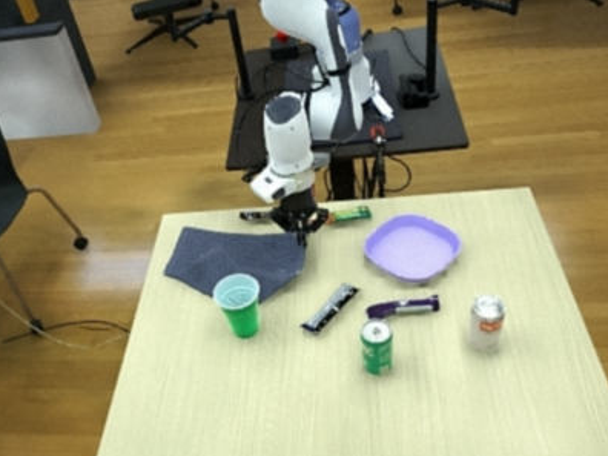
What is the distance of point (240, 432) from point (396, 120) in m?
0.891

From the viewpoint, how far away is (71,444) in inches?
75.39

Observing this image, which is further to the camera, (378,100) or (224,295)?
(378,100)

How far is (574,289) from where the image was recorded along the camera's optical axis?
2200 millimetres

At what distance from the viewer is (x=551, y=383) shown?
1.146m

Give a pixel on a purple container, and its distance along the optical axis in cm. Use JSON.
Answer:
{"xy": [436, 244], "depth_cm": 142.0}

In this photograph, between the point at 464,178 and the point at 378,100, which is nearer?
the point at 378,100

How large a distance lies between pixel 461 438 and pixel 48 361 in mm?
1634

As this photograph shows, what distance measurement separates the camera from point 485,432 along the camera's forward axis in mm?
1087

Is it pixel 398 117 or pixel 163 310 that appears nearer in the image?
pixel 163 310

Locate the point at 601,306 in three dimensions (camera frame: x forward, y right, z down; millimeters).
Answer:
(2137, 951, 254)

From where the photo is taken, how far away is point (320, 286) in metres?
1.368

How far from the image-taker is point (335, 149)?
1.549 metres

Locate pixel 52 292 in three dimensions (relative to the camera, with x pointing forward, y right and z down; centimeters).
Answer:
(245.1, -103.7, 26.6)

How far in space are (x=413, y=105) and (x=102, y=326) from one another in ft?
4.612

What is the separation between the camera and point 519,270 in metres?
1.346

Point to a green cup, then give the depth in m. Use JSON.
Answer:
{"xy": [244, 323], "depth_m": 1.235}

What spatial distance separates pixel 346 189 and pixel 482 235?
43.3 centimetres

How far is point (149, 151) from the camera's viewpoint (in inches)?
124.81
